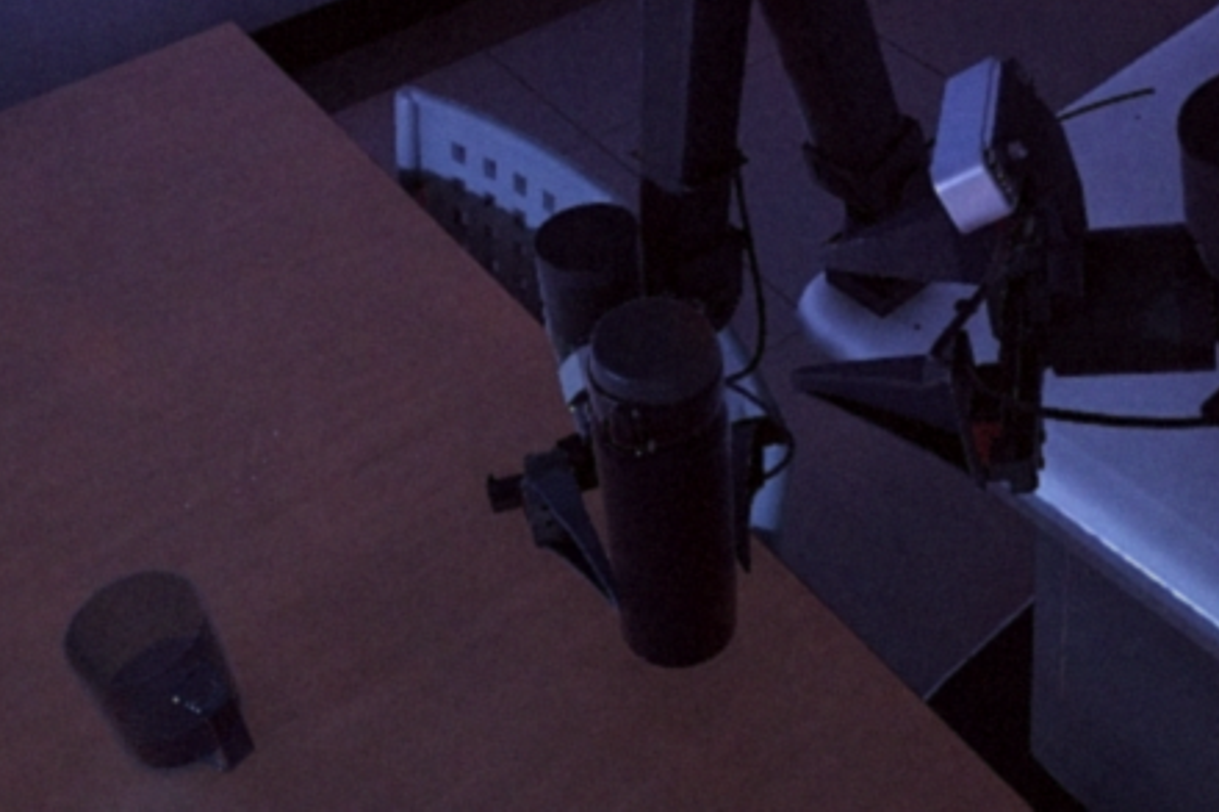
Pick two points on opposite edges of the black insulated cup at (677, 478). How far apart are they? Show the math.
True size ≈ 6.4 cm
Edge pixels: (598, 488), (730, 473)
Size in pixels = √((730 − 598)² + (488 − 473)²) = 133 px
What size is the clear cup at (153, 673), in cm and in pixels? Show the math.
True size ≈ 12.0 cm
Edge pixels: (112, 579), (196, 769)
Size in pixels = √((196 − 112)² + (769 − 579)²) = 208 px
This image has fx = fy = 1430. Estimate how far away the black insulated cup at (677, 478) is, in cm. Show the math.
Distance = focal length × true size ÷ size in pixels = 1430 × 6.4 ÷ 133 = 68.8 cm
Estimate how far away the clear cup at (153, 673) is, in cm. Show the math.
Distance = focal length × true size ÷ size in pixels = 1430 × 12.0 ÷ 208 = 82.5 cm
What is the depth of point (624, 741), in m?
0.826
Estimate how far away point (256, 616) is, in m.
0.900
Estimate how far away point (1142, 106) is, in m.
1.248
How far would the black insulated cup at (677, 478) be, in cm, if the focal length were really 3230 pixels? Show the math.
Distance = focal length × true size ÷ size in pixels = 3230 × 6.4 ÷ 133 = 155.4 cm
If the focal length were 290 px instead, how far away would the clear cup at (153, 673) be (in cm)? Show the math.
Distance = focal length × true size ÷ size in pixels = 290 × 12.0 ÷ 208 = 16.7 cm
